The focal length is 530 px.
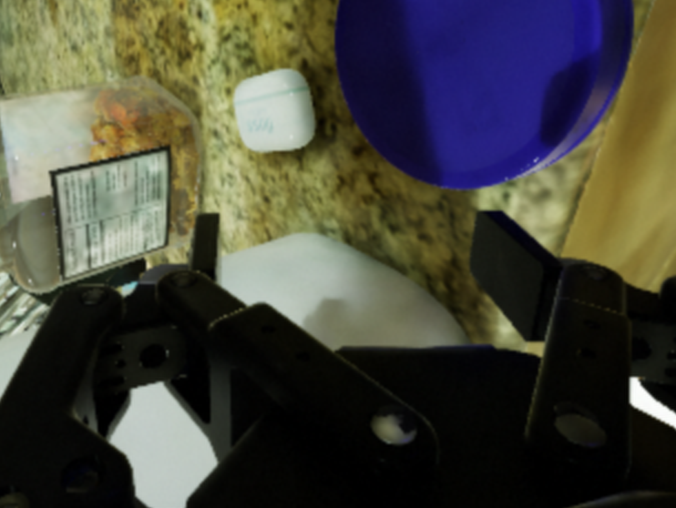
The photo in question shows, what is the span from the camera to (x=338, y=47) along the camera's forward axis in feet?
0.769

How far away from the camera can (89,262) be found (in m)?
0.371

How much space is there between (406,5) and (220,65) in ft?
0.582

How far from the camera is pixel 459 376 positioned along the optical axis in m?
0.100

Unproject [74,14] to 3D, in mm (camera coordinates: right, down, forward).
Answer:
(-288, -260, 511)

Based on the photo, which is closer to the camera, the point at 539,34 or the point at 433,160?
the point at 539,34

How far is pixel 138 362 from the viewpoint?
4.39 inches

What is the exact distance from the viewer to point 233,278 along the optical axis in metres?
0.253

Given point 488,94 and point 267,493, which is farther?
point 488,94

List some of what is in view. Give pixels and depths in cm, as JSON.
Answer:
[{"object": "clear jar", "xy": [116, 189], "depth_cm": 34.9}]

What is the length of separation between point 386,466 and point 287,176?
26.6 centimetres

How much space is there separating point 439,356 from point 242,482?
0.144 feet

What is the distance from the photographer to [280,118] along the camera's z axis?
0.916 feet

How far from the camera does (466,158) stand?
8.24 inches

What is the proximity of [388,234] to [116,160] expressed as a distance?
0.190 metres

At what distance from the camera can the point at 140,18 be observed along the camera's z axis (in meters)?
0.404

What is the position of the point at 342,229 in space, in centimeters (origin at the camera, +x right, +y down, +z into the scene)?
(0.0, -1.6, 30.6)

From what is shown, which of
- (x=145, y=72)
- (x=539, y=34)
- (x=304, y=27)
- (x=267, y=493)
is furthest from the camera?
(x=145, y=72)
